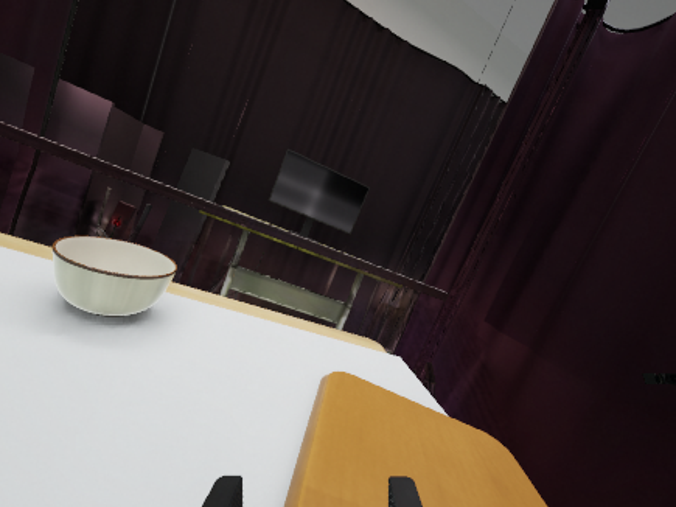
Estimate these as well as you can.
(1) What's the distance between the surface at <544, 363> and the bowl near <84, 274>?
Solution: Close to 1.483 m.
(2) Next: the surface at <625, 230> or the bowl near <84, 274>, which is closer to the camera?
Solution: The closer one is the bowl near <84, 274>.
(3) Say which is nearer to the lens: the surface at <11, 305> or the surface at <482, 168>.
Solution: Looks like the surface at <11, 305>.
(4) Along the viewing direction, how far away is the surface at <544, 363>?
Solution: It's 1.160 m away.
